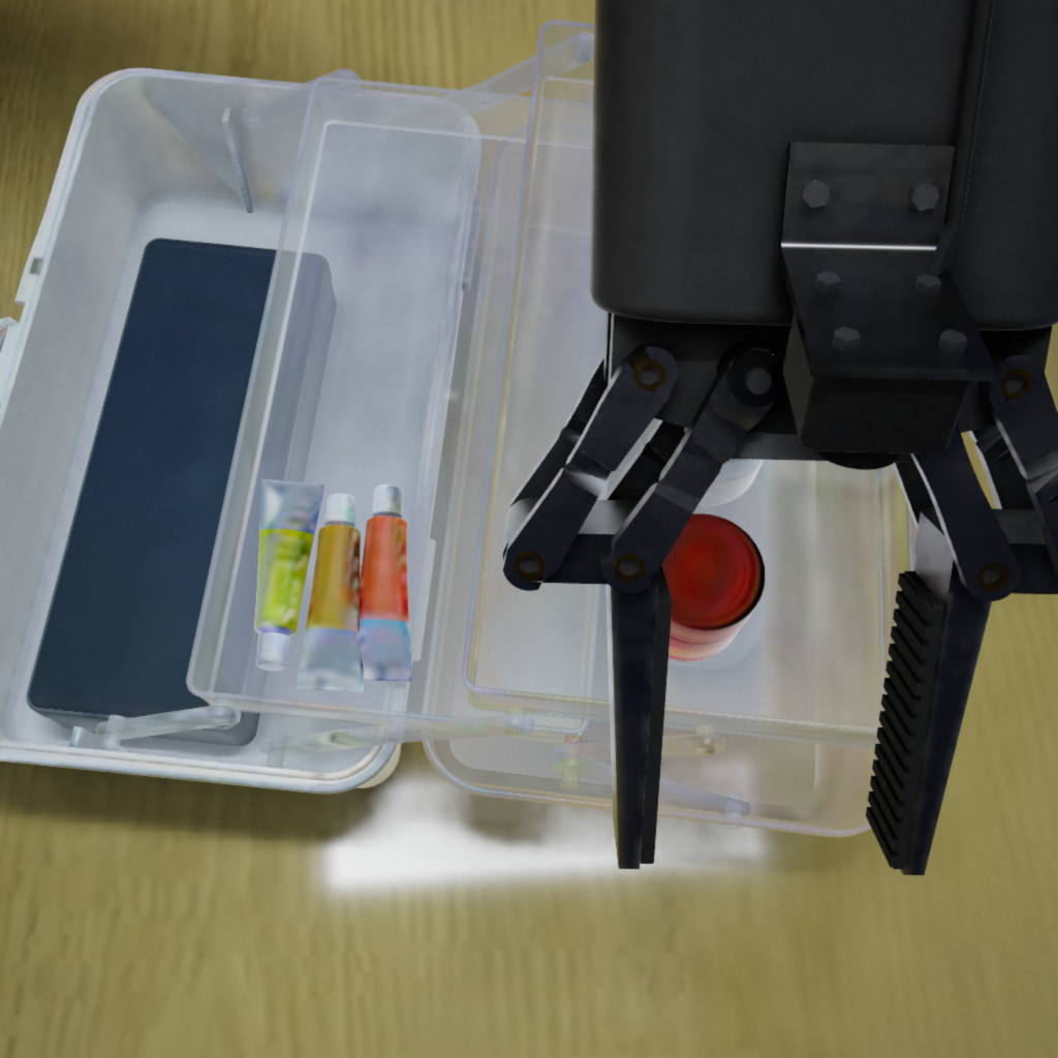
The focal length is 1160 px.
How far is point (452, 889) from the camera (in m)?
0.41
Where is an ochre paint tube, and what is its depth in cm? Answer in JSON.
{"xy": [341, 660], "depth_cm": 35.9}
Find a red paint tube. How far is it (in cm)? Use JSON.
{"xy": [377, 578], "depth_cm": 36.6}
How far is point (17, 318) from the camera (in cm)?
49.0
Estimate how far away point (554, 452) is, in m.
0.24
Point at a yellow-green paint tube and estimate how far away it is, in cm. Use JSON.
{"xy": [287, 580], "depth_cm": 36.3}
